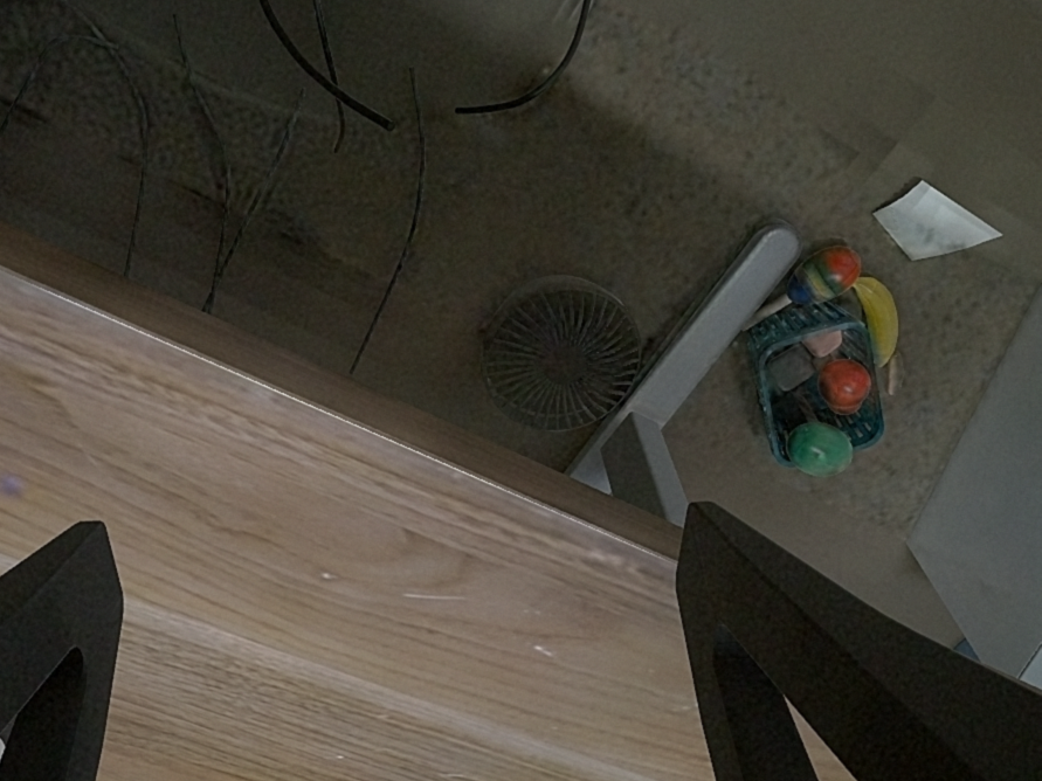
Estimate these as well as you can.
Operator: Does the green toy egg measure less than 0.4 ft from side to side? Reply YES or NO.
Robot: YES
